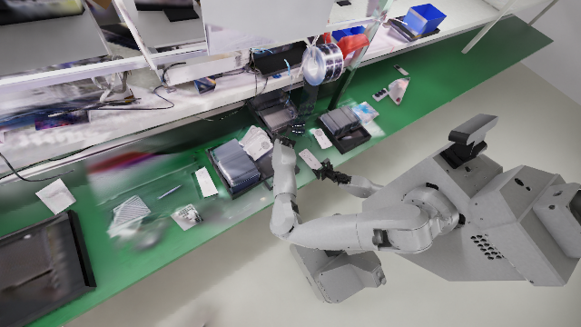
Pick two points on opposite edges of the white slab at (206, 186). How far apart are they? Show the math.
Physical span ≈ 18.2 cm
Endpoints: (198, 169), (211, 196)
Apparent span = √((211 - 198)² + (196 - 169)²) = 30 px
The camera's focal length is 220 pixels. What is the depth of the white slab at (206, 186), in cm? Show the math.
Depth = focal length · physical span / apparent span = 220 · 18.2 / 30 = 133.5 cm
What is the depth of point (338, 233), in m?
0.689
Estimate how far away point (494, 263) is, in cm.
60.2
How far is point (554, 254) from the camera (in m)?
0.479
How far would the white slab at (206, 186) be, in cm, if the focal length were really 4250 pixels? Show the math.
Depth = focal length · physical span / apparent span = 4250 · 18.2 / 30 = 2578.3 cm
